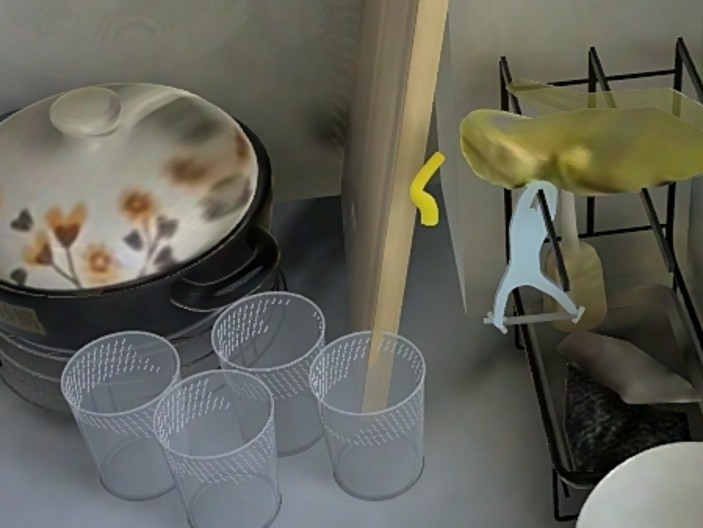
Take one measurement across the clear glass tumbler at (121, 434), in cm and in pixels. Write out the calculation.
Physical span ≈ 11.6 cm
Edges: (121, 332), (121, 499)
Span in the image = 499 − 332 = 167 px
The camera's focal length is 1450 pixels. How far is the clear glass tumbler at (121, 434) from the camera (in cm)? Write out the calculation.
Distance = focal length × physical span ÷ span in the image = 1450 × 11.6 ÷ 167 = 100.7 cm
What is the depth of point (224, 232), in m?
1.032
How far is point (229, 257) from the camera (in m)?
1.029
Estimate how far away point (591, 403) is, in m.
0.989
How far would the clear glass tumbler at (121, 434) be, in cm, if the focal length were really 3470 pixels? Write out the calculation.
Distance = focal length × physical span ÷ span in the image = 3470 × 11.6 ÷ 167 = 241.0 cm
